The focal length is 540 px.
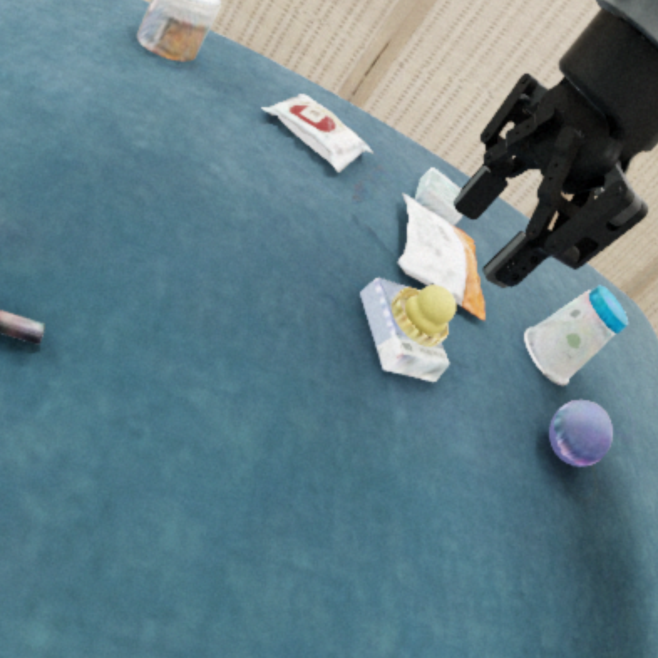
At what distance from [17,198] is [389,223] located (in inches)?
13.56

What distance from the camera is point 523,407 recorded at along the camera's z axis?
0.460 m

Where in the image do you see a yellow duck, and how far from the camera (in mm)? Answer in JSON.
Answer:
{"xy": [432, 318], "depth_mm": 373}

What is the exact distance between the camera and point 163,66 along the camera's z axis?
1.587 ft

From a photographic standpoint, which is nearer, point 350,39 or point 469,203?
point 469,203

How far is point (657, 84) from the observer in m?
0.226

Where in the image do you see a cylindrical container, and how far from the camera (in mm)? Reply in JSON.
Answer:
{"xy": [171, 17], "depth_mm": 461}

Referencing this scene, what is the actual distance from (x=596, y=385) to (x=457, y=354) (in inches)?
10.10

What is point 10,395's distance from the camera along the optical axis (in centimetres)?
21.7

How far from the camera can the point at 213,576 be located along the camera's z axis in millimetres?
224

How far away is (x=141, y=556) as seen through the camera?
211mm

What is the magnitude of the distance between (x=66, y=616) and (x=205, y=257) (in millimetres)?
238

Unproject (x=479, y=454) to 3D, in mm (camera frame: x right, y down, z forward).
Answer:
(113, 92, 385)

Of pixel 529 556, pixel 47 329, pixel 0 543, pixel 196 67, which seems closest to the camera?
pixel 0 543

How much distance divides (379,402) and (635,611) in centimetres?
31.8

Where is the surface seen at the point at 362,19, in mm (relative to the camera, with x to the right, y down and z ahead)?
(98, -717, 1119)

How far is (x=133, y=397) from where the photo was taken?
0.841 ft

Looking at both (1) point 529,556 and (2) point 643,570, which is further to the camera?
(2) point 643,570

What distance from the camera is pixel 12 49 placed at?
37.3cm
